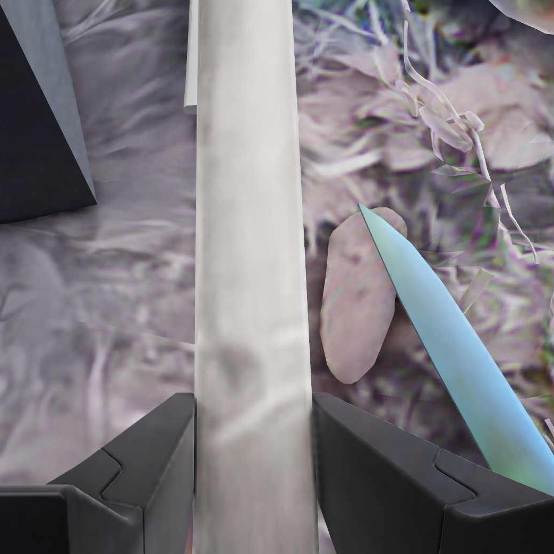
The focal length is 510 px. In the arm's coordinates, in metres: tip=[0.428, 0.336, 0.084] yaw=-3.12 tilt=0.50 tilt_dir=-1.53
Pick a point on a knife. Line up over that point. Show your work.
Knife: at (468, 380)
Where the gripper would land: (226, 421)
Offset right in the picture ≈ 0.071 m
Offset up in the picture ≈ 0.012 m
Picture right, in the arm's axes = (cos(yaw), sin(yaw)) = (cos(-3.12), sin(-3.12)) = (-1.000, -0.022)
Picture up, in the arm's axes = (-sin(yaw), cos(yaw)) = (0.022, -1.000)
Move = offset right * picture right + offset up * picture up = 0.071 * (-1.000, -0.022) + 0.012 * (0.022, -1.000) = (-0.071, -0.014) m
New position = tip + move = (0.428, 0.336) + (-0.071, -0.014) = (0.357, 0.322) m
Length of the move = sqrt((-0.071)^2 + (-0.014)^2) = 0.072 m
Lined up before moving (within 0.02 m)? 0.072 >= 0.02, so no
